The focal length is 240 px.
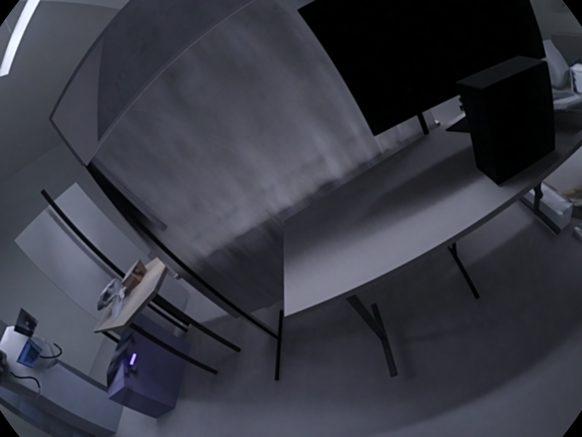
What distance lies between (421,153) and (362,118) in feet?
0.74

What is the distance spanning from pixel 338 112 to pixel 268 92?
232mm

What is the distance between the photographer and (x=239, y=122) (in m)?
0.73

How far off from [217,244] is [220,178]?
1.016 feet

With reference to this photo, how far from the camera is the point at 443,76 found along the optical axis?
45.7cm

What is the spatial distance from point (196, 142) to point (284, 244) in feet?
1.51

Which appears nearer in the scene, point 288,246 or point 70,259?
point 288,246

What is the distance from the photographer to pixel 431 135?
0.70 meters

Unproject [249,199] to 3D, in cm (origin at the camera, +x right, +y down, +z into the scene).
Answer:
(-15.4, -7.2, 88.7)

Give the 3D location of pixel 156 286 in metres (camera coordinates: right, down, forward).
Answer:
(-0.730, 0.366, 1.125)

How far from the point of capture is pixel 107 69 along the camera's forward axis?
0.53 m

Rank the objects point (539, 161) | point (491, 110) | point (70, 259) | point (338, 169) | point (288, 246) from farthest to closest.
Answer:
point (70, 259)
point (338, 169)
point (288, 246)
point (539, 161)
point (491, 110)

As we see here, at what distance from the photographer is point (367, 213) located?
0.63 meters

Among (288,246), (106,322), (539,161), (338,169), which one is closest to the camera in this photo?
(539,161)

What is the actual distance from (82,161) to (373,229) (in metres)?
1.09

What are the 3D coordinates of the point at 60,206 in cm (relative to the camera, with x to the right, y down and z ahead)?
(-204.9, -10.7, 143.0)

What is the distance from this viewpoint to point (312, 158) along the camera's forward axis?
810 mm

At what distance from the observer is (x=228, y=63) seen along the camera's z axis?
61.9 cm

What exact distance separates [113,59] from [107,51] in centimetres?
4.6

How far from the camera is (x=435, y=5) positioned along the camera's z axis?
345mm

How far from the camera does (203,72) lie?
62.5cm

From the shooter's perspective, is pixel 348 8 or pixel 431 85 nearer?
pixel 348 8

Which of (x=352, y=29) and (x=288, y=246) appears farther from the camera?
(x=288, y=246)
